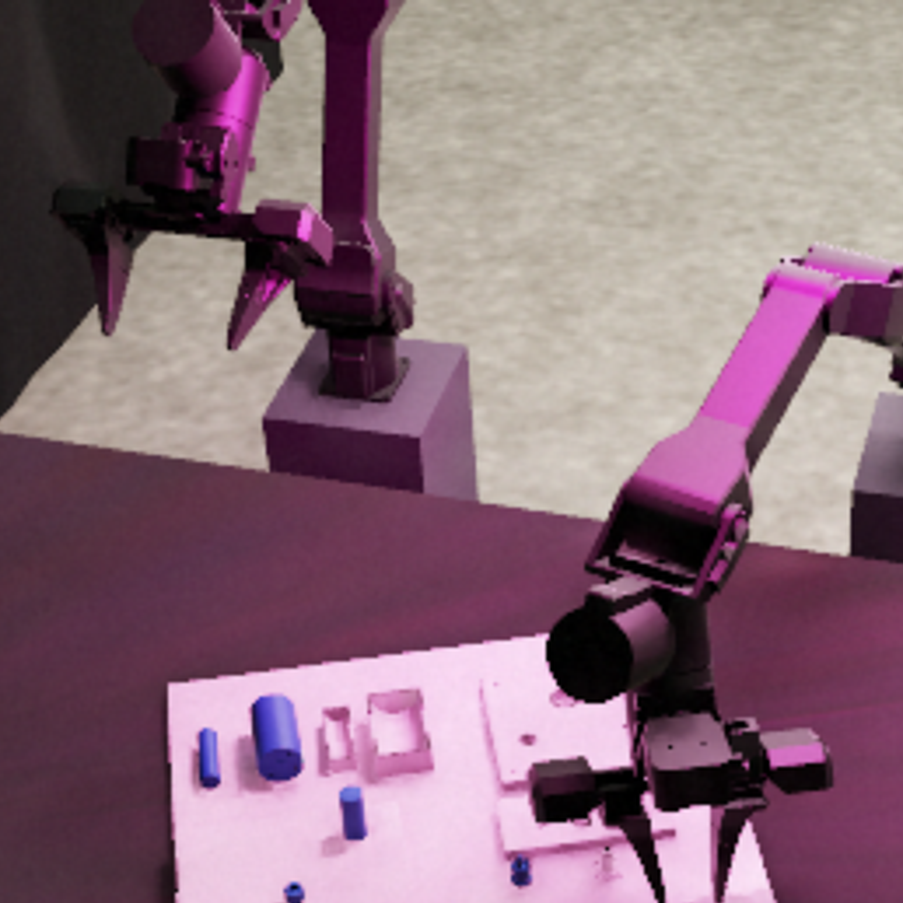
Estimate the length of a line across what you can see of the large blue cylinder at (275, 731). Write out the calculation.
Real span ≈ 6.5 cm
Edge pixels: (269, 693), (283, 781)
Span in pixels = √((283 − 269)² + (781 − 693)²) = 89 px
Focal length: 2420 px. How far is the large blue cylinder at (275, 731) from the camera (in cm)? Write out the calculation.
Depth = focal length × real span / span in pixels = 2420 × 6.5 / 89 = 176.7 cm
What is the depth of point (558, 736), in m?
1.685
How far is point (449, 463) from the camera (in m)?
2.103
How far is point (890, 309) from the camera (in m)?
1.586
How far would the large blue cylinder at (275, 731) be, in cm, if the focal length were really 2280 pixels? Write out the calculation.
Depth = focal length × real span / span in pixels = 2280 × 6.5 / 89 = 166.5 cm
